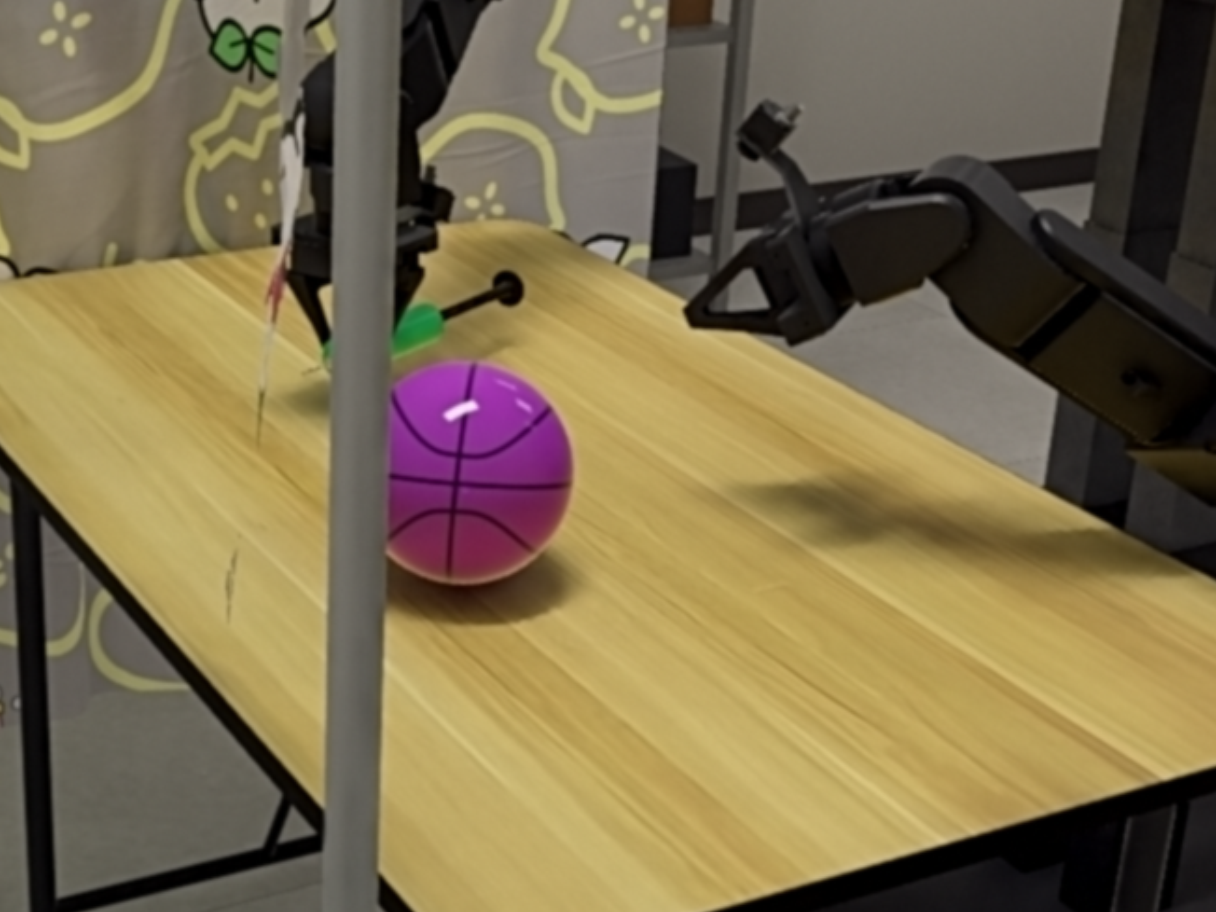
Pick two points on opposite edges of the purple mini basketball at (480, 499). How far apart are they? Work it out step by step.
True size ≈ 12.7 cm
Edges: (478, 581), (484, 363)
Size in pixels = √((484 − 478)² + (581 − 363)²) = 218 px
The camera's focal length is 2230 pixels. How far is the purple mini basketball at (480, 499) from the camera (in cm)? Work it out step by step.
Depth = focal length × true size / size in pixels = 2230 × 12.7 / 218 = 129.9 cm
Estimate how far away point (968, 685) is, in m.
1.234
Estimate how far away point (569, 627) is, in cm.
128.8
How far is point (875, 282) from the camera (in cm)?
132.3
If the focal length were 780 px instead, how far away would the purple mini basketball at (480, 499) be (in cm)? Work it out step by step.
Depth = focal length × true size / size in pixels = 780 × 12.7 / 218 = 45.4 cm
